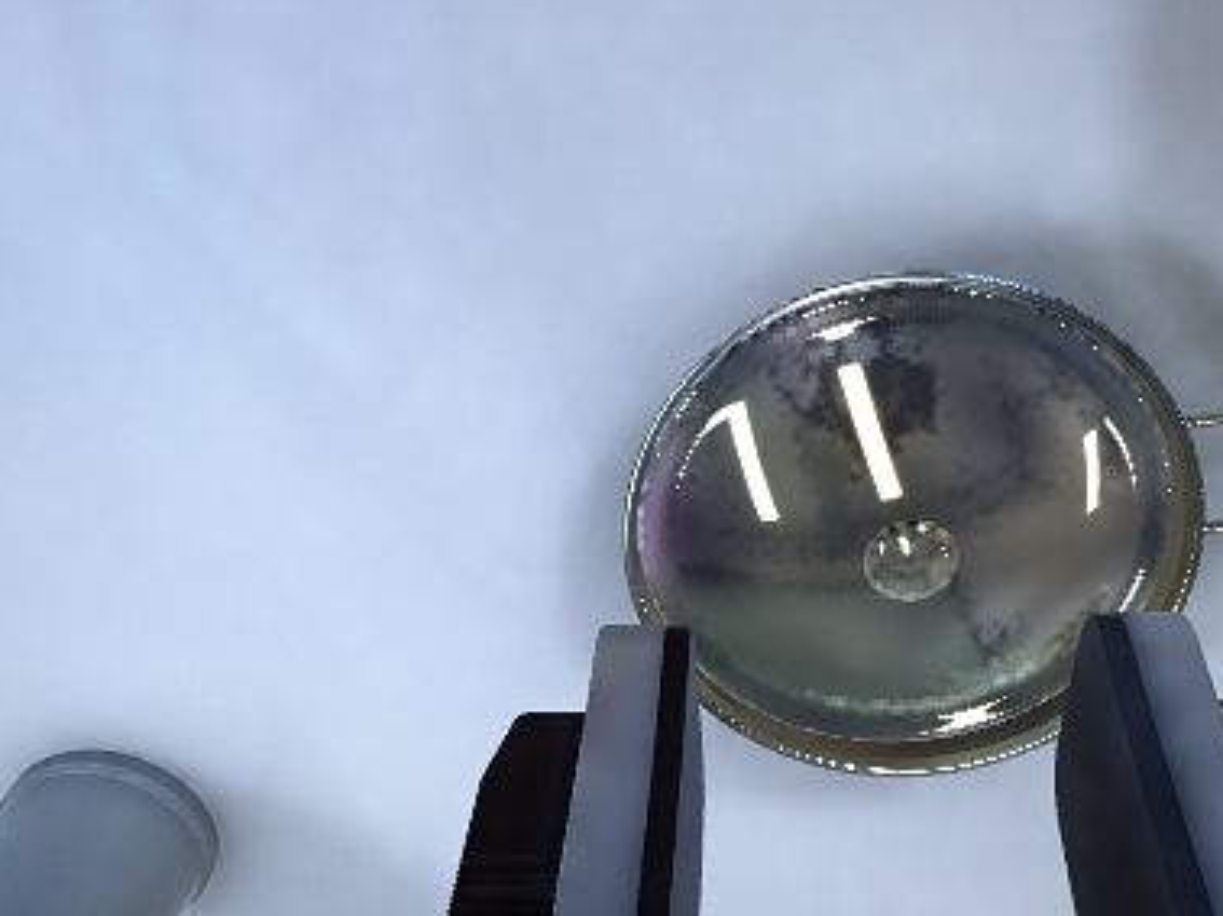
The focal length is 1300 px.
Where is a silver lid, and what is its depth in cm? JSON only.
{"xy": [878, 448], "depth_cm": 20.8}
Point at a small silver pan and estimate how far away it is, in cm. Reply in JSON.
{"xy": [1192, 516], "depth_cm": 22.2}
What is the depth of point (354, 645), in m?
0.267
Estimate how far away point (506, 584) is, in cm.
26.0
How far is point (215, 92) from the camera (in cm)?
21.8
